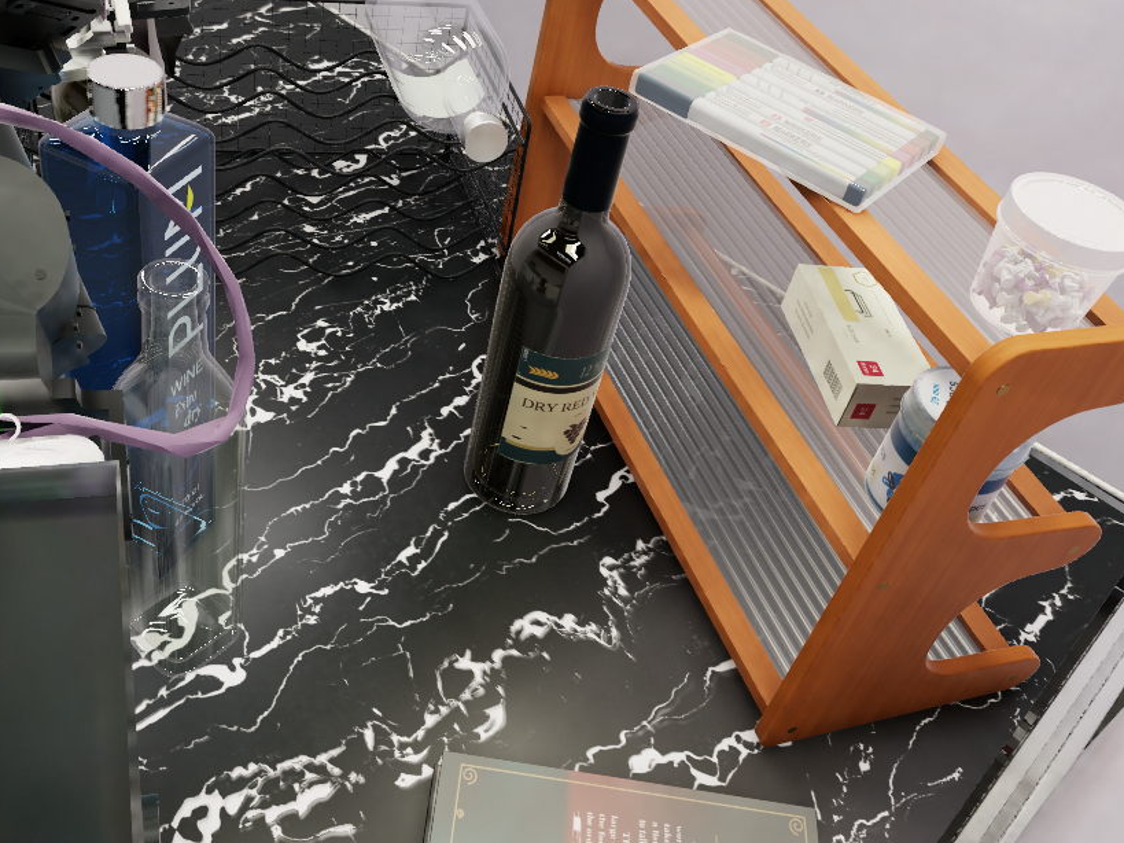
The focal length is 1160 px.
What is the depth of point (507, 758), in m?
0.65
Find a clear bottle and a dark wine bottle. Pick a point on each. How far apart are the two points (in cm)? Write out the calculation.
Clear bottle: at (446, 72), depth: about 85.3 cm
Dark wine bottle: at (535, 412), depth: about 71.2 cm
Gap across the image: about 25.7 cm
Depth gap = 85.3 - 71.2 = 14.1 cm
Straight-line distance = sqrt(gap across the image^2 + depth gap^2) = sqrt(25.7^2 + 14.1^2) = 29.3 cm
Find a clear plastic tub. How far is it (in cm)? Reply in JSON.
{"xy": [1023, 305], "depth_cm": 50.7}
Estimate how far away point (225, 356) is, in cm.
84.7
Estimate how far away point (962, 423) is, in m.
0.50
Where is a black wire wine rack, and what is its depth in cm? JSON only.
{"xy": [460, 175], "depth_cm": 103.4}
